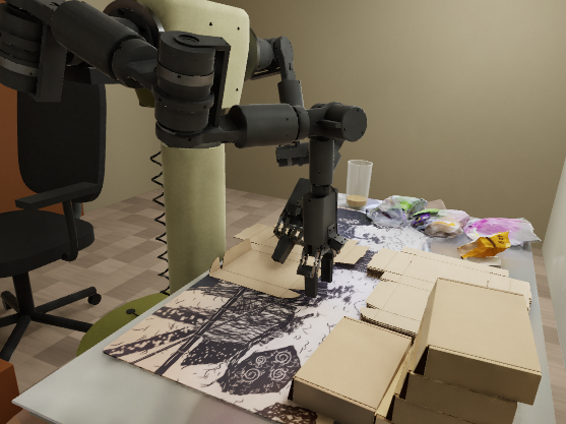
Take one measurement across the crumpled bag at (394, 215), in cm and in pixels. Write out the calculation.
True size ≈ 10.0 cm
Endpoints: (393, 227), (397, 195)
Size in the image = √((397 − 393)² + (227 − 195)²) = 32 px
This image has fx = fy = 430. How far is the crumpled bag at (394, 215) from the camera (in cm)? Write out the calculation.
Distance = focal length × true size / size in the image = 430 × 10.0 / 32 = 134.4 cm
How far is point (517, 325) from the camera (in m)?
0.552
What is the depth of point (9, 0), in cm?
63.0
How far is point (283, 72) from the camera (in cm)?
133.7
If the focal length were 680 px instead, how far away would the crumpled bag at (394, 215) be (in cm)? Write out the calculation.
Distance = focal length × true size / size in the image = 680 × 10.0 / 32 = 212.5 cm
